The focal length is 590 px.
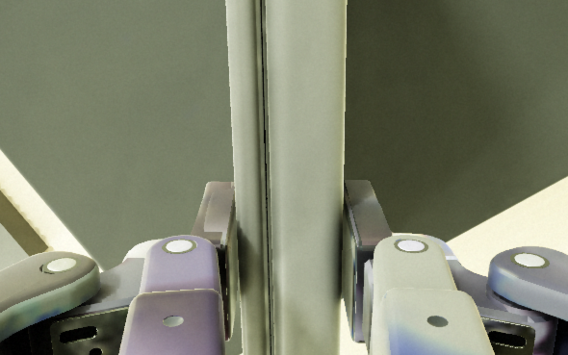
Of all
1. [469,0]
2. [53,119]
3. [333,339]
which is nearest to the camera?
[333,339]

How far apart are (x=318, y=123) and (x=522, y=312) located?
48 mm

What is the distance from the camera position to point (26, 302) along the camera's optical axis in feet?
0.27

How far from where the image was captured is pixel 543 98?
356 mm

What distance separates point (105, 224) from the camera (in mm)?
410

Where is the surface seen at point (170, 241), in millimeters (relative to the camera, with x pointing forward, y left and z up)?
(101, 19, -11)

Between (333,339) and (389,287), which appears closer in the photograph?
(389,287)

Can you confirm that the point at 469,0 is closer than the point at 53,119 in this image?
Yes

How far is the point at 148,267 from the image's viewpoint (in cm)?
9.2

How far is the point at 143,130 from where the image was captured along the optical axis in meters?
0.38

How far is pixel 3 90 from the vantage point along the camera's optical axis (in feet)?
1.26

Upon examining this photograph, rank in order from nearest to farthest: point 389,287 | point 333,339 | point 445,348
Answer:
point 445,348, point 389,287, point 333,339

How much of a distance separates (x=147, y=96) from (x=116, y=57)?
0.03m

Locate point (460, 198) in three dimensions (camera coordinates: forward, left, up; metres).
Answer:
(0.382, -0.114, -0.014)

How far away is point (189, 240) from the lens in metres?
0.10

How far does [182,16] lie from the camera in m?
0.36

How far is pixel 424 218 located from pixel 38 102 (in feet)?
0.86

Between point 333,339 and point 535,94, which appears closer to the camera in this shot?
point 333,339

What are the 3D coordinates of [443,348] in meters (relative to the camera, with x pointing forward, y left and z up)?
(0.065, -0.018, -0.019)

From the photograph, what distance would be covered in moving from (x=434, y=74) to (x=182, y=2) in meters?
0.16

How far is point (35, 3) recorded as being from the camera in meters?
0.36

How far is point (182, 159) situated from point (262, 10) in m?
0.27

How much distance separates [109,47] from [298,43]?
0.949 feet
